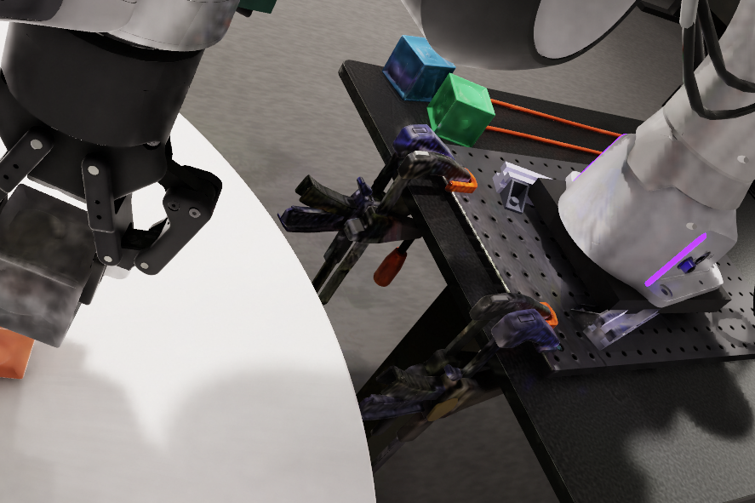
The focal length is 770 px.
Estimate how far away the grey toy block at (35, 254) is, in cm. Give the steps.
True size ≈ 7.6 cm
Edge pixels: (7, 329), (57, 198)
Size in pixels = √((57 − 7)² + (329 − 198)²) = 140 px
Distance = focal length × true size / size in pixels = 770 × 7.6 / 140 = 41.8 cm
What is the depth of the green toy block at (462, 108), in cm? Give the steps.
True size ≈ 7.8 cm
Edge pixels: (443, 138), (478, 84)
Size in pixels = √((478 − 443)² + (138 − 84)²) = 64 px
Distance = focal length × true size / size in pixels = 770 × 7.8 / 64 = 93.8 cm
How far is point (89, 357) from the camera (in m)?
0.52
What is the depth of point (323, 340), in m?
0.64
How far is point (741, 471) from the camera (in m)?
0.77
